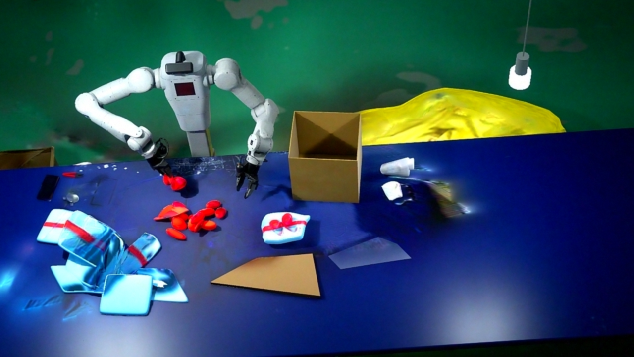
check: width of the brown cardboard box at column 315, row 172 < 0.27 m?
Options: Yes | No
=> No
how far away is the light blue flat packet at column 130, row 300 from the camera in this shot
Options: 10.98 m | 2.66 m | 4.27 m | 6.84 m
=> 4.27 m
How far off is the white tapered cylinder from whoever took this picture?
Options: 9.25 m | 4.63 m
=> 4.63 m
